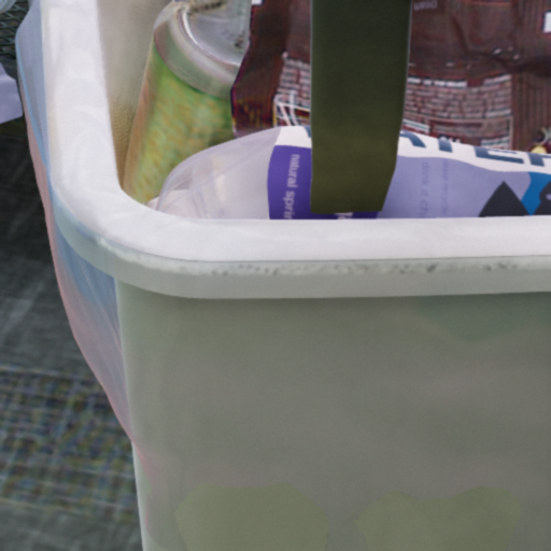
In this photo, of the spot at pixel (513, 70) and the spot at pixel (383, 115), the more distant one is the spot at pixel (513, 70).
The spot at pixel (513, 70) and the spot at pixel (61, 419) sit about forty-three centimetres from each other.
Measured in 3D, the distance from the spot at pixel (154, 236) to the spot at pixel (383, 115) is six centimetres.
The camera's distance to the spot at pixel (382, 178) comes out to thirty-eight centimetres.
Straight-line distance, the spot at pixel (107, 179) to the spot at pixel (524, 66): seventeen centimetres.
The additional distance from the camera to the spot at pixel (524, 66), beyond the spot at pixel (154, 236), is fourteen centimetres.
Relative to the camera, the spot at pixel (61, 419) is deeper than the spot at pixel (107, 179) by forty-eight centimetres.
